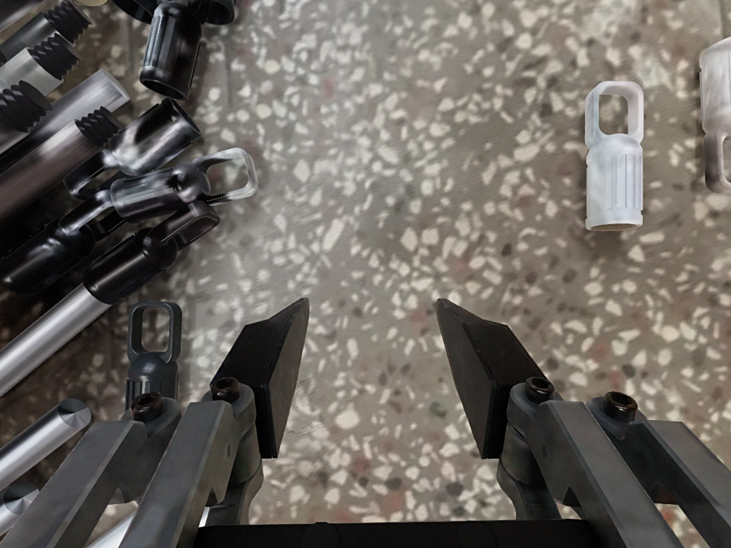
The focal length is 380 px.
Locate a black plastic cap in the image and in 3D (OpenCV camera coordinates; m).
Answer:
(121, 262), at (-0.141, -0.007, 0.218)

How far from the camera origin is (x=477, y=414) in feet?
0.296

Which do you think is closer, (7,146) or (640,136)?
(7,146)

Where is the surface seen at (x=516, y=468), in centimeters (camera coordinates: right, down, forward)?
(2.9, 3.8, 7.5)

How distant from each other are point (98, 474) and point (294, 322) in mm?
62

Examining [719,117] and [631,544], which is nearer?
[631,544]

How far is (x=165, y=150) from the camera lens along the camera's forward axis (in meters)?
0.227

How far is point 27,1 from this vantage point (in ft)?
0.721

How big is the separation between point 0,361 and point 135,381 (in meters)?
0.087

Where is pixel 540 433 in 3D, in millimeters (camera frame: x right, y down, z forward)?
(29, 27, 65)

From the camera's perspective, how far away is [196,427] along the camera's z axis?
0.184 feet

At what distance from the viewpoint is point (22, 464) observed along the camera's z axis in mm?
225

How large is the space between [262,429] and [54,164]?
23.8cm

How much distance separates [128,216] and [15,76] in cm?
9.1

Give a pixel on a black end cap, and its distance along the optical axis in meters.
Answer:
(148, 372), 0.216 meters

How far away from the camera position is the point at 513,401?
0.240ft

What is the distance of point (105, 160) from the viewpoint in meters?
0.219

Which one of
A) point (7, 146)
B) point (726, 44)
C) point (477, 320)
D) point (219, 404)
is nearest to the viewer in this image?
point (219, 404)

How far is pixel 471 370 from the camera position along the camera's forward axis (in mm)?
95
